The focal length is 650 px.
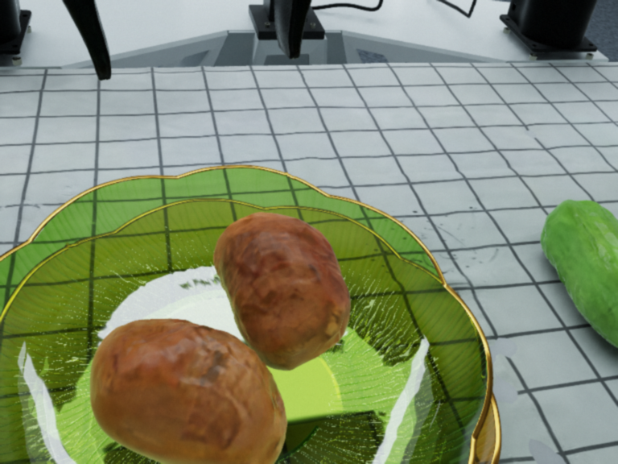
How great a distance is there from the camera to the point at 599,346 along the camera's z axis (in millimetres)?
394

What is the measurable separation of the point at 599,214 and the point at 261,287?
0.246 meters

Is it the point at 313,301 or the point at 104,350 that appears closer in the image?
the point at 104,350

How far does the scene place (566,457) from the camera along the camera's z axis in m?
0.334

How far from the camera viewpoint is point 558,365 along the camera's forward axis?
380 mm

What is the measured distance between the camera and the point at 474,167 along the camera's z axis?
1.757 ft

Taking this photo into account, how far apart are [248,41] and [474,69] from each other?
0.247 m

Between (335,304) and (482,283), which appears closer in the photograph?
(335,304)

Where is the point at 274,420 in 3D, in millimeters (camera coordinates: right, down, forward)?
(-14, 77, 265)

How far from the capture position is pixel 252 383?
0.258 m

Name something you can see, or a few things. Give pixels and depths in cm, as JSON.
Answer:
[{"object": "orange brown potato", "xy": [266, 279], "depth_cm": 31.0}, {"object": "black wire", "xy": [370, 8], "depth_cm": 75.8}]

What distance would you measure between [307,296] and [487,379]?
3.68 inches

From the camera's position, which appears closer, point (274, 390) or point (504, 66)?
point (274, 390)

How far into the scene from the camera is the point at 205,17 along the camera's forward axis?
726mm

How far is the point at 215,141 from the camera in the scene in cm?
52.6

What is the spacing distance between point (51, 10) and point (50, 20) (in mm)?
28

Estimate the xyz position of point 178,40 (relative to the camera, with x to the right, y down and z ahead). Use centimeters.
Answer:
(-13.6, -19.9, 67.4)

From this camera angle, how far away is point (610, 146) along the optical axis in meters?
0.585
